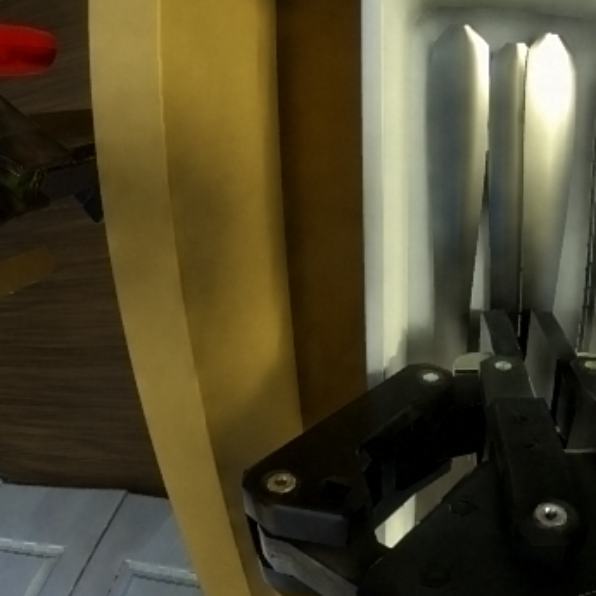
Relative to the camera, the point at column 439, row 154 is deeper than the point at column 159, row 166 by 0.065 metres.
The depth gap between the point at column 161, row 401 and the farther knife @ column 539, row 175 is 0.042 metres.
The estimated depth of the point at column 73, row 322 from the camera is 1.096 metres.
The point at column 550, row 439 is at a depth of 0.083 metres.
The range from the camera to the point at column 166, row 19 is 0.079 metres.
The knife @ column 539, row 175 and the point at column 159, row 166 are 0.112 metres apart.
